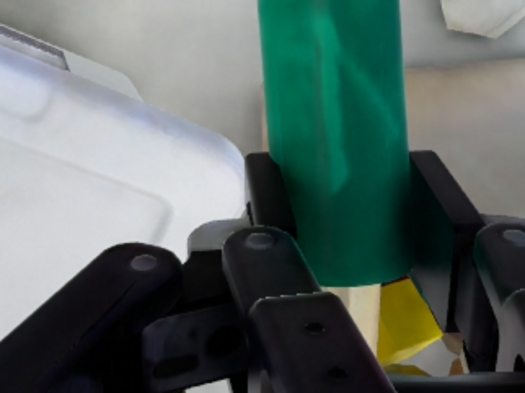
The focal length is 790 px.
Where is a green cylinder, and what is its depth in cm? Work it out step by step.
Position in the image: (357, 77)
Endpoints: (267, 137), (407, 128)
Size in pixels = √((407 - 267)² + (137 - 128)²) = 140 px
Real size ≈ 2.8 cm
Depth = focal length · real size / size in pixels = 790 · 2.8 / 140 = 15.8 cm
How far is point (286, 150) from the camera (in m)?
0.157
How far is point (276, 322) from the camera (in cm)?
9.8
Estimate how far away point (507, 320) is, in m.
0.107
